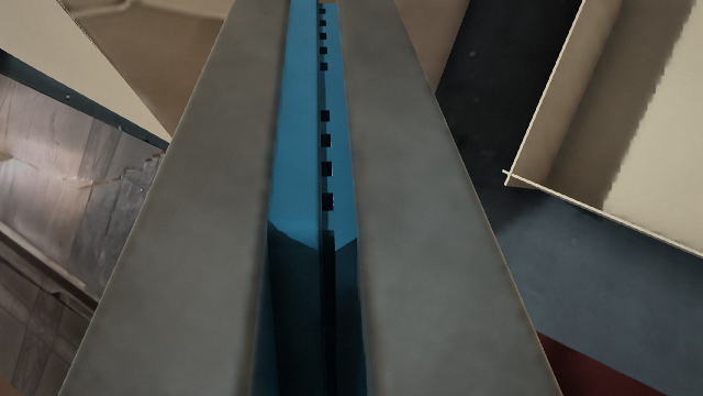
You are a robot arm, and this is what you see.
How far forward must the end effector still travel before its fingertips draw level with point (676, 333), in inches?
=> 4.0 inches
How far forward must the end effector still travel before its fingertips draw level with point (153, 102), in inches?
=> 3.4 inches
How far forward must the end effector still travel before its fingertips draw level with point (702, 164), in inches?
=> 5.1 inches
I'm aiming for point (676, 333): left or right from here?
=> right
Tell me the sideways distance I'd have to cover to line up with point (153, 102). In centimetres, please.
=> left 4.2 centimetres
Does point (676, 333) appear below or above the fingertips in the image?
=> below
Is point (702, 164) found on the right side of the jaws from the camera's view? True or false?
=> true
